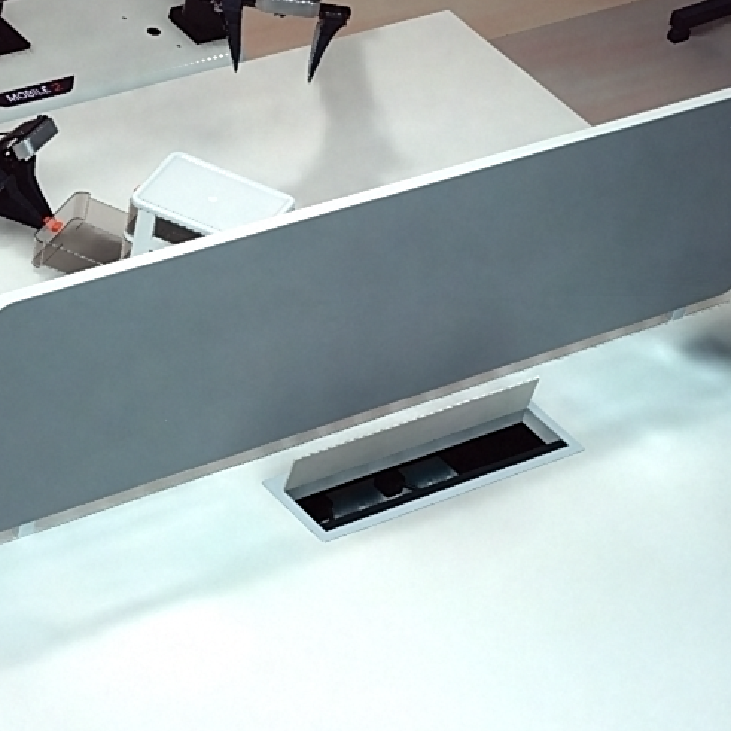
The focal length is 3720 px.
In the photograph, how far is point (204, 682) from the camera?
3.944 m

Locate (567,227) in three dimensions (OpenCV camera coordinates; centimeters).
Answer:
(23.9, -16.4, 439.6)

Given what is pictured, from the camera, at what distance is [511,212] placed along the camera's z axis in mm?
4307

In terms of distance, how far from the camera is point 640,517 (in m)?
4.321

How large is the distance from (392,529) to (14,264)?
2.011 ft

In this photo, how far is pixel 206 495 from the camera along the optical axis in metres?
4.200

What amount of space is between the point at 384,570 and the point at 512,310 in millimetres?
428

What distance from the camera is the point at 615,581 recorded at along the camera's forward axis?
4216mm

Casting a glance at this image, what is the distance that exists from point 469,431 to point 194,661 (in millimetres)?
588

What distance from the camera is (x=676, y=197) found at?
4.504 m

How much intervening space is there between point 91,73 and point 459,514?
36.97 inches

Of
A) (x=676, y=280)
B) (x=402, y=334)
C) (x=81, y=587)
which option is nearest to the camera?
(x=81, y=587)

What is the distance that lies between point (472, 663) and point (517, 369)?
1.846 feet

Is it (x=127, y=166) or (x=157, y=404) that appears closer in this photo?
(x=157, y=404)

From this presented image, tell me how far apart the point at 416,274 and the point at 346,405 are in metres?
0.181

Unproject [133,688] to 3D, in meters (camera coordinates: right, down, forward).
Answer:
(-0.245, 0.340, 3.915)

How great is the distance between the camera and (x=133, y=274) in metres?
3.941

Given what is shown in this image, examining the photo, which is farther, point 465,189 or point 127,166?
point 127,166

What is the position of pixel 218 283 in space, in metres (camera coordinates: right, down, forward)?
(-0.160, -0.089, 4.040)

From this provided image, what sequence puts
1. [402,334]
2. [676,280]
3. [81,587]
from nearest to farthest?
1. [81,587]
2. [402,334]
3. [676,280]

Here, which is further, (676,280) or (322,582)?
(676,280)

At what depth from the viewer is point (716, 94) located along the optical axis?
4.455 metres

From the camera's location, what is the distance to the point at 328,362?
424.8 centimetres
